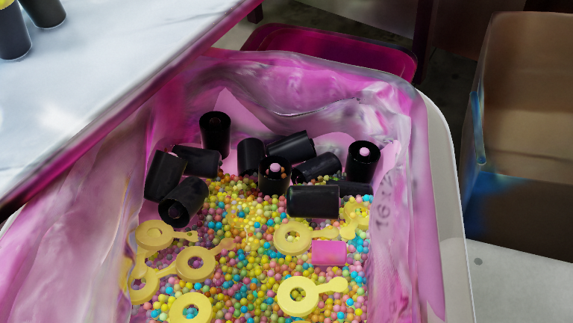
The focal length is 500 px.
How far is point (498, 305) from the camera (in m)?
0.700
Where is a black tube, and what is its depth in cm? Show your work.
Pixel: (303, 202)
Edges: (286, 202), (340, 202)
Size in the image = 340 - 286 = 54 px
Real size ≈ 4.7 cm
Depth = focal length · real size / size in the image = 500 · 4.7 / 54 = 43.5 cm
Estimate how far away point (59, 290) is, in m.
0.308
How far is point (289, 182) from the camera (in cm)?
46.1
